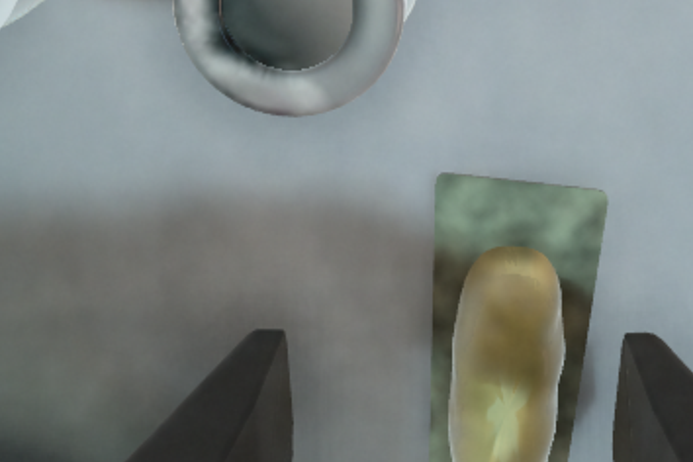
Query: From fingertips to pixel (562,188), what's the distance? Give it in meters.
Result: 0.021
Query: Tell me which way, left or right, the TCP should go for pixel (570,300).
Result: right
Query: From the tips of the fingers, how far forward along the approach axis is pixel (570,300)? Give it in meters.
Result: 0.008
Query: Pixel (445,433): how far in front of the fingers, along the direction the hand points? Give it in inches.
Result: 0.2
